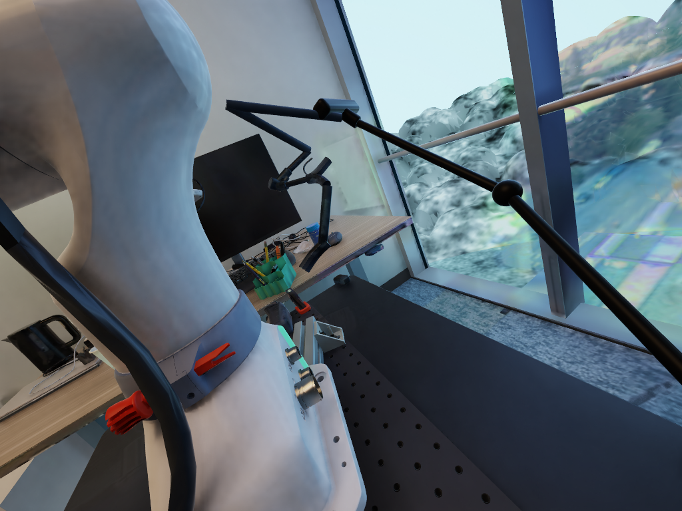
Prompt: Give the depth of pixel (x=632, y=321) relative to the camera.
A: 38.7 cm B: 22.1 cm
Response: B

Prompt: Say which is more distant from the camera: the green pen organizer @ (x=282, y=279) or pixel (x=597, y=395).
A: the green pen organizer @ (x=282, y=279) B: pixel (x=597, y=395)
Response: A

Prompt: Estimate the distance from the camera to the black electric kettle @ (x=45, y=340).
A: 49.3 cm B: 100.1 cm C: 142.7 cm D: 70.3 cm
Response: B

